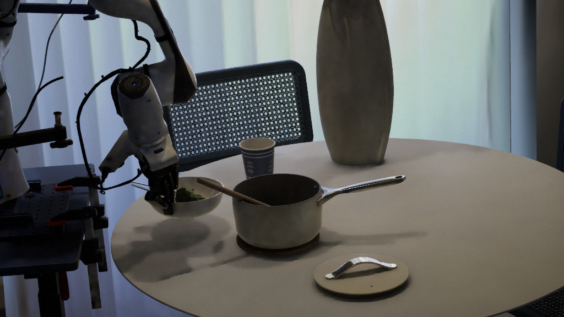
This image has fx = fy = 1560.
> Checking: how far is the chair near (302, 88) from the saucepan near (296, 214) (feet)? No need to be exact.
4 feet
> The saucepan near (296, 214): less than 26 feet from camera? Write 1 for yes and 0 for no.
1
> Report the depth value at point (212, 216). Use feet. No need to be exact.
12 feet
